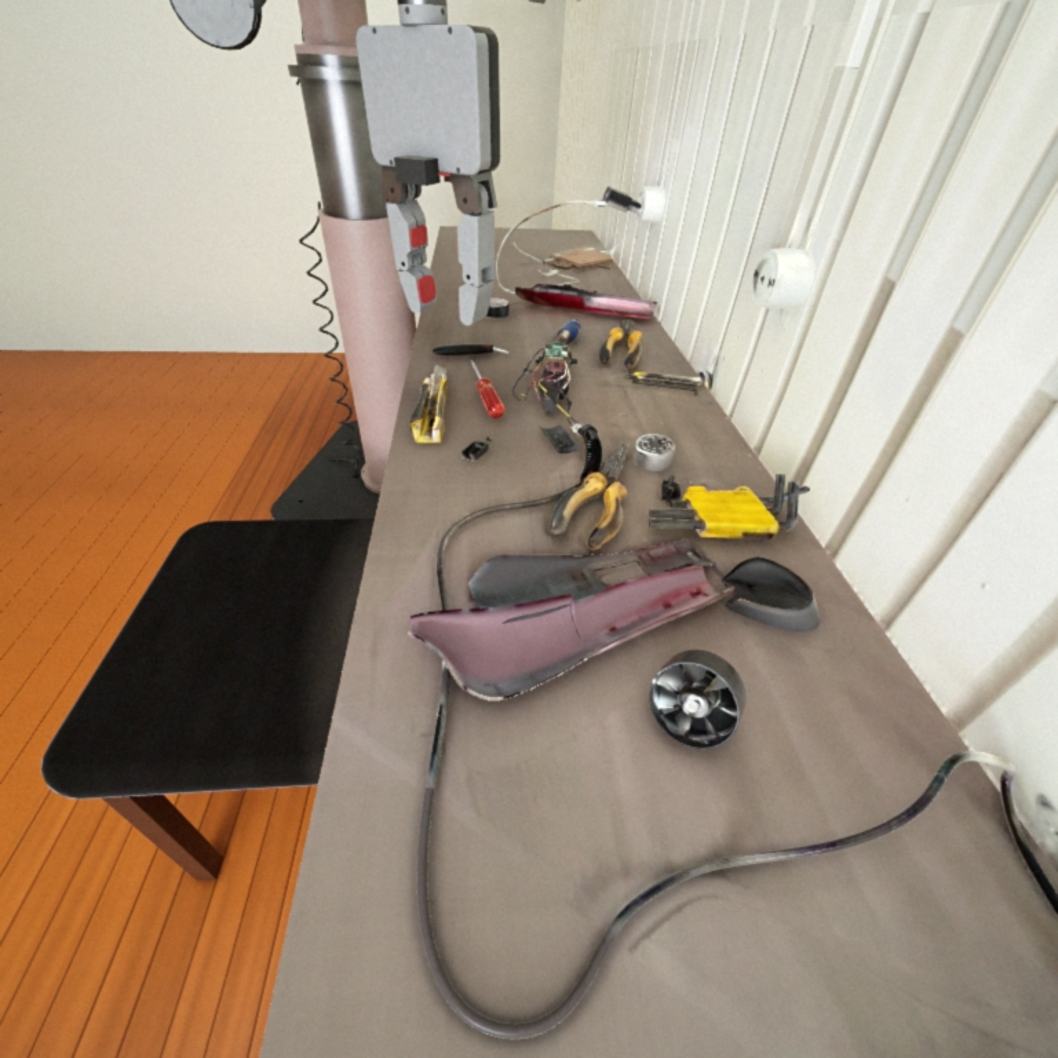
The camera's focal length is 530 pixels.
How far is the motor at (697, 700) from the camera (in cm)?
33.1
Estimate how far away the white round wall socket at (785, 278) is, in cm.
51.3
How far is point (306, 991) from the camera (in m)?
0.239
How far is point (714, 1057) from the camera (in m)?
0.228
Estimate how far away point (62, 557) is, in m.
1.433
